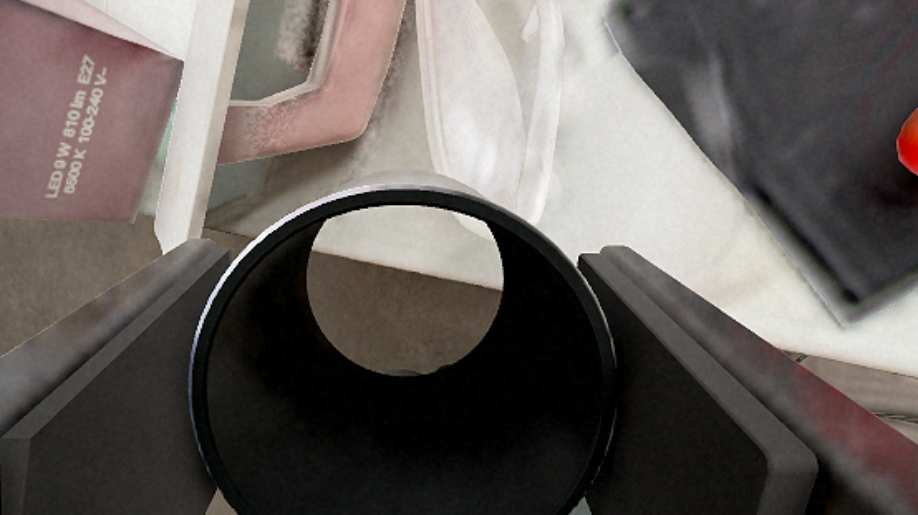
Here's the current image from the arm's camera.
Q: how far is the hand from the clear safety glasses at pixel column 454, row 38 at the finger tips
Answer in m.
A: 0.169
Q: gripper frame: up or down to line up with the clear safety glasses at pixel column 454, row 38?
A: up
